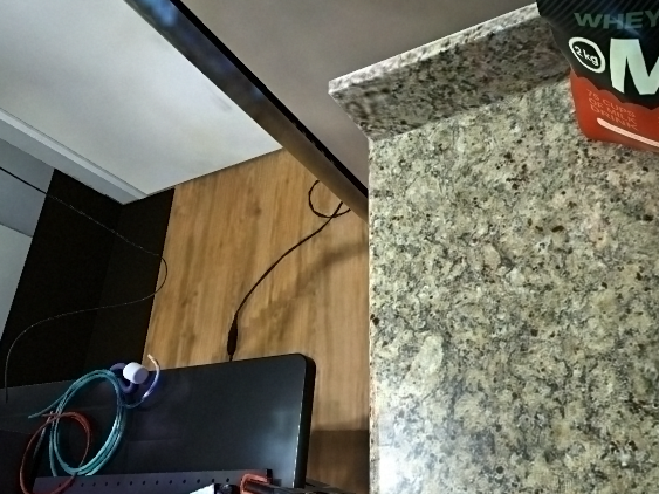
**Question:** How much more distant from the viewpoint is the spot at column 521, row 255 than the spot at column 606, row 5? Round it.
**Answer:** 16 centimeters

**Question:** Which of these two is further from the camera: the spot at column 182, row 422, the spot at column 412, row 411?
**Answer:** The spot at column 182, row 422

**Question:** how far away is the spot at column 465, row 205 from the camera in this shot
Round it.
**Answer:** 62 centimeters

**Question:** How far does the spot at column 506, row 411 lie from the point of view of this shot? Round it.
**Answer:** 50 centimeters

**Question:** In the actual world, the spot at column 506, row 411 is how far from the spot at column 521, row 255? Round it.
**Answer:** 16 centimeters

**Question:** Find the distance between the spot at column 562, row 446 and the camera. Round it.
**Answer:** 45 centimeters

